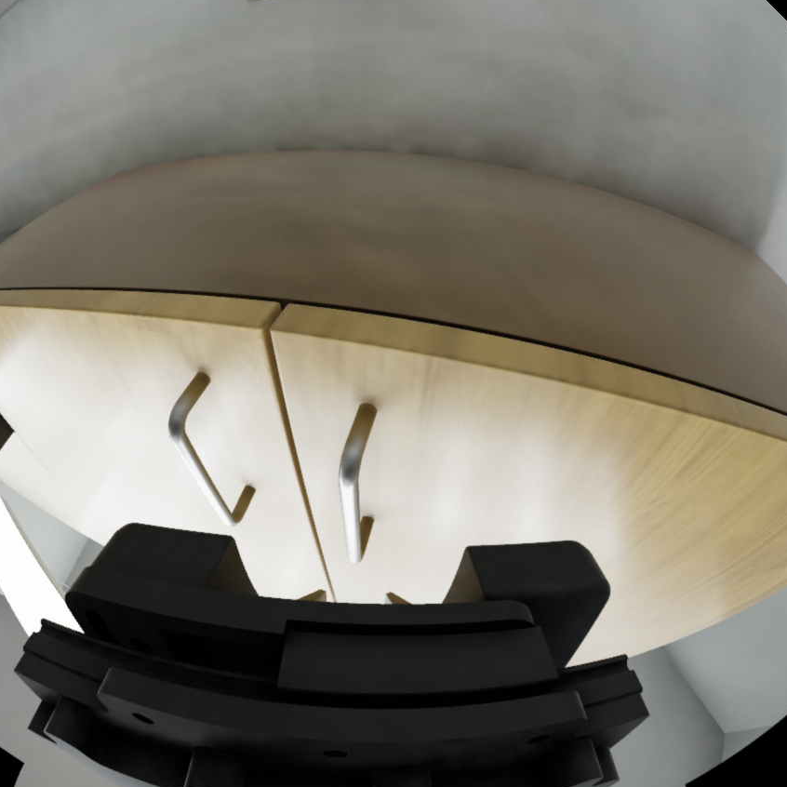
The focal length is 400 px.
For the jaws to reach the point at (217, 304), they need to travel 0.06 m left, 0.11 m up and 0.05 m forward.
For the jaws to reach the point at (674, 508), they need to travel 0.17 m right, 0.02 m up and 0.02 m forward.
For the jaws to reach the point at (403, 116), they need to travel 0.04 m right, 0.29 m up and 0.33 m forward.
